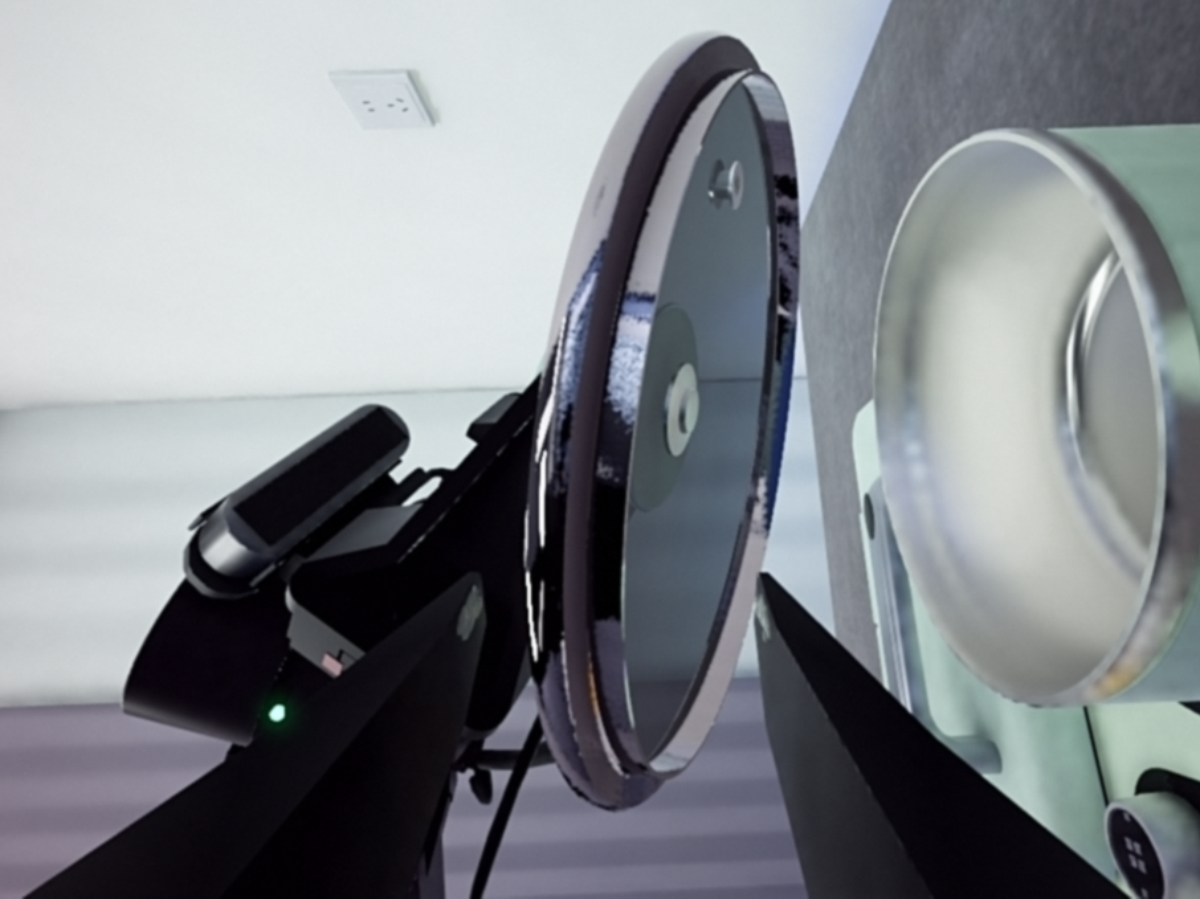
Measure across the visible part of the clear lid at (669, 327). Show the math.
Actual size ≈ 12.7 cm
Edges: (609, 811), (706, 30)
Apparent size = √((706 - 609)² + (811 - 30)²) = 787 px
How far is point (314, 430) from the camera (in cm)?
172.6
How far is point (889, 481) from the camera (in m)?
0.26
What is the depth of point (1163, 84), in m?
0.29
